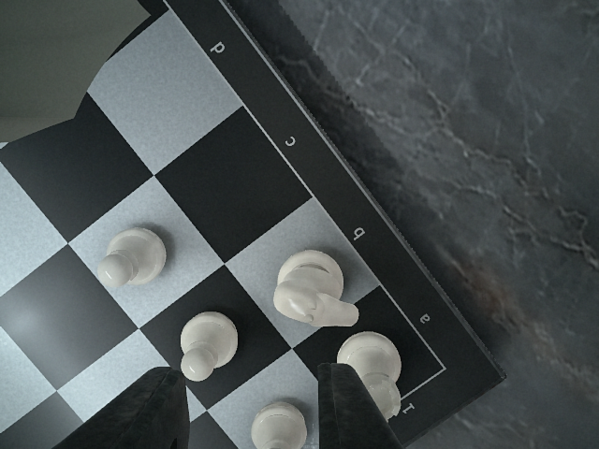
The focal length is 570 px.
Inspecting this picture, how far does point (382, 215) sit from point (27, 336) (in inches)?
4.28

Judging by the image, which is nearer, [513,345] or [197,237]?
[197,237]

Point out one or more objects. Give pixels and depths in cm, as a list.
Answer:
- white chess knight (318, 300): 13.3 cm

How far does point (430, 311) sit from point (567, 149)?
0.07 m

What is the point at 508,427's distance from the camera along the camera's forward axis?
0.19 meters

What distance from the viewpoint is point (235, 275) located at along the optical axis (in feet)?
0.54

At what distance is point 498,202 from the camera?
176 mm

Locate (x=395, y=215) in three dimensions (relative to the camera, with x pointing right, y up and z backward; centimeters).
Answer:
(3.0, 0.3, -17.7)

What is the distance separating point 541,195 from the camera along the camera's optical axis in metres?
0.17

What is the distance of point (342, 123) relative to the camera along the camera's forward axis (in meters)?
0.17

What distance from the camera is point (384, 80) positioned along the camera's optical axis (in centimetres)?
17.1

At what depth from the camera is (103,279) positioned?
138mm

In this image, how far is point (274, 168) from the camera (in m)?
0.16

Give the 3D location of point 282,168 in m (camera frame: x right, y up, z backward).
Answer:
(-0.005, 0.015, -0.158)

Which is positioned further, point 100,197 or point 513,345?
point 513,345

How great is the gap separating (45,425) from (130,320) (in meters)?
0.04

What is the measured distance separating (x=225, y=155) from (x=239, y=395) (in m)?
0.07
